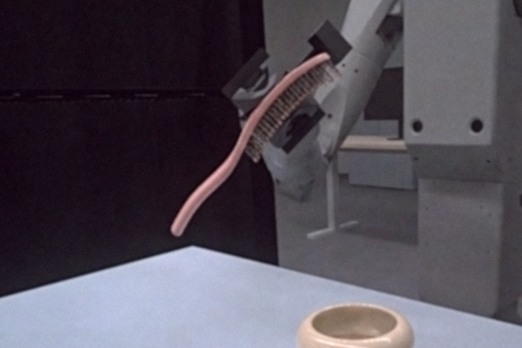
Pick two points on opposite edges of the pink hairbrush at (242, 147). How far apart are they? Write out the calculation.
Real size ≈ 19.7 cm
Endpoints: (182, 209), (328, 60)
Size in the image = √((328 − 182)² + (209 − 60)²) = 209 px
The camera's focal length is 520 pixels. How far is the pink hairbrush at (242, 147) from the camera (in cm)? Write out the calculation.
Depth = focal length × real size ÷ size in the image = 520 × 19.7 ÷ 209 = 49.0 cm
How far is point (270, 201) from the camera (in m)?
2.08
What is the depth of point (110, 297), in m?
0.82
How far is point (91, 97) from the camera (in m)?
1.50
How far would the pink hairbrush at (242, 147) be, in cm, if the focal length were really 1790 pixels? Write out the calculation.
Depth = focal length × real size ÷ size in the image = 1790 × 19.7 ÷ 209 = 168.7 cm
